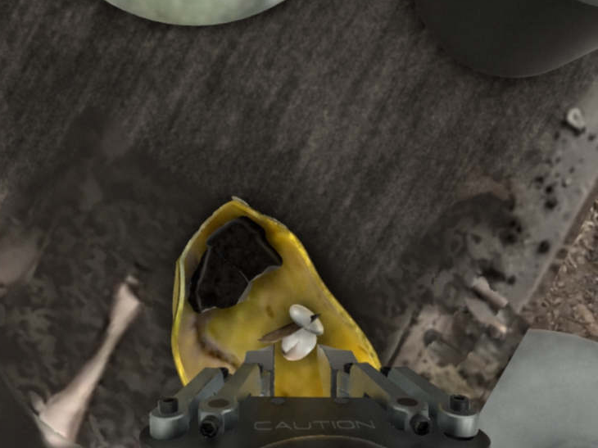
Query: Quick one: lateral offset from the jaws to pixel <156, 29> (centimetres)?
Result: Left 7.3 cm.
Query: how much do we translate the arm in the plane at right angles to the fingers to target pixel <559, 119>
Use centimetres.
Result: Right 14.2 cm / up 12.1 cm.
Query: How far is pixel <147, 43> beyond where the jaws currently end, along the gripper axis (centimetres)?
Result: 2.7 cm.
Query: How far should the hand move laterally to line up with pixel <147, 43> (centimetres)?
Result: Left 7.8 cm.
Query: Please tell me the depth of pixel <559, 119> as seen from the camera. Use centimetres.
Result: 23.9 cm.
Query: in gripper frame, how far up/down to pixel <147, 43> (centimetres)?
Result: Up 15.9 cm.
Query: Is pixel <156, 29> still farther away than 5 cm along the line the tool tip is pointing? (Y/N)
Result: N.
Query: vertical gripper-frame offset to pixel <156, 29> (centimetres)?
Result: Up 16.6 cm.
